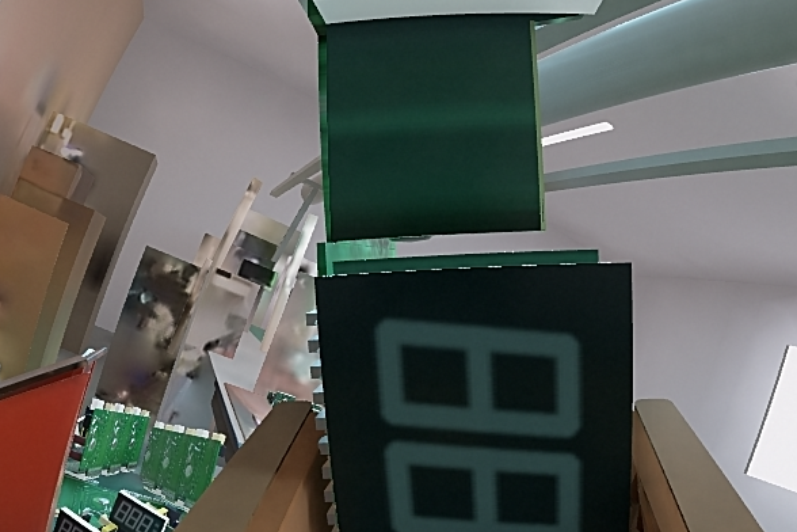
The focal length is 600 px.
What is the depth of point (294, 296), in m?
1.428
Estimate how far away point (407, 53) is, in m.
0.053
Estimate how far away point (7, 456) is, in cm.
28.2
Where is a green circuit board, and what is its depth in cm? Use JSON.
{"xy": [426, 372], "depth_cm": 5.0}
